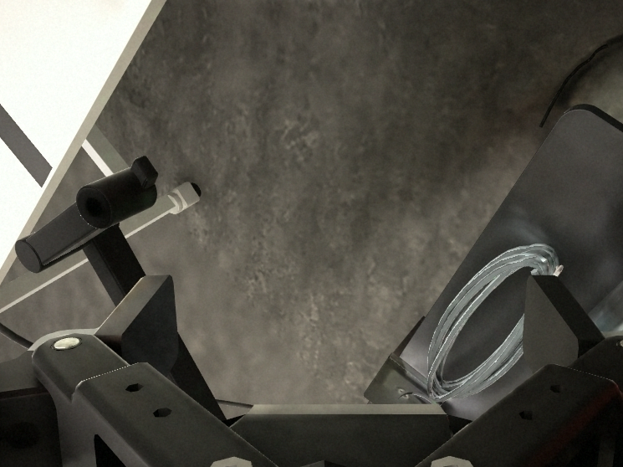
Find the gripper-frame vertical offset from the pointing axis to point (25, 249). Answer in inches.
2.8 inches down
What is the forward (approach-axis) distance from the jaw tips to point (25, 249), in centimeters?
~26.0 centimeters
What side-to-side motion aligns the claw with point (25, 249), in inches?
8.5 inches to the left
